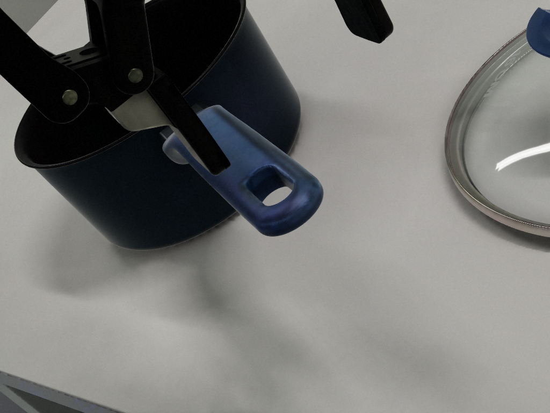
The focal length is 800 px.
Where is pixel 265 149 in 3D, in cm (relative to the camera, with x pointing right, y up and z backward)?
(-0.4, 2.3, -31.6)

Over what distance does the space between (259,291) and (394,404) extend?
0.12 meters

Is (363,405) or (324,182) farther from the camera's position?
(324,182)

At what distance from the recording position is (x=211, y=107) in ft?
1.24

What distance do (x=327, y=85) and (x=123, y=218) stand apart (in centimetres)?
16.3

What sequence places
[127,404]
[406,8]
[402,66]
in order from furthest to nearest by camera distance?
[406,8], [402,66], [127,404]

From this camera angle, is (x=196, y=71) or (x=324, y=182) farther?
(x=196, y=71)

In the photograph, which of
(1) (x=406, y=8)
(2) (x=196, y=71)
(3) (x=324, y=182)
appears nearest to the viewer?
(3) (x=324, y=182)

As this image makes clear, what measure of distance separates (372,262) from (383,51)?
0.19 m

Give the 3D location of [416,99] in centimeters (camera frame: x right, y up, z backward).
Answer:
(8.3, 6.3, -47.0)

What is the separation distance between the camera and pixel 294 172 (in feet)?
0.96

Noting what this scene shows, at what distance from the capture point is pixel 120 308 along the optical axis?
1.564 feet

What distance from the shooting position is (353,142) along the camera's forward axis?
473 millimetres

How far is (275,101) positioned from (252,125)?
27 millimetres

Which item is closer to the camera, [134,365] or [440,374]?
[440,374]

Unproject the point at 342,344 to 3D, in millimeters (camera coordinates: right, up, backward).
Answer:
(31, -63, -367)

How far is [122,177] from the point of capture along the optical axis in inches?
17.66

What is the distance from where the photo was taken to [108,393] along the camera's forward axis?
42.8 cm

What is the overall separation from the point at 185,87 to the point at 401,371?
1.072 ft

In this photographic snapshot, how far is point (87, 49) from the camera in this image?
0.23 metres

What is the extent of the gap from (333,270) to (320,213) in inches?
1.86

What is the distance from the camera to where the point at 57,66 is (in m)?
0.22

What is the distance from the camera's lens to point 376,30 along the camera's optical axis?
0.26 meters
